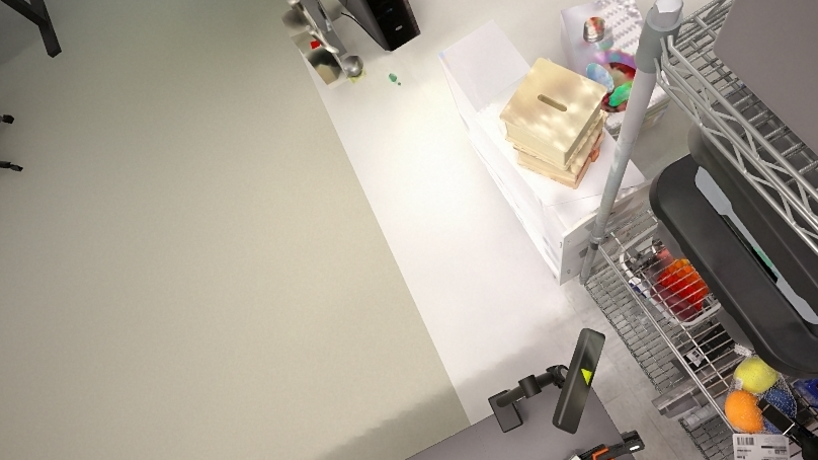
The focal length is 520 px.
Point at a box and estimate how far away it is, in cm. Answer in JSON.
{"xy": [547, 120], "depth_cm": 108.1}
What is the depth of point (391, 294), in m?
2.157
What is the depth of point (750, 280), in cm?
92.4
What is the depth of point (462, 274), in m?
2.105
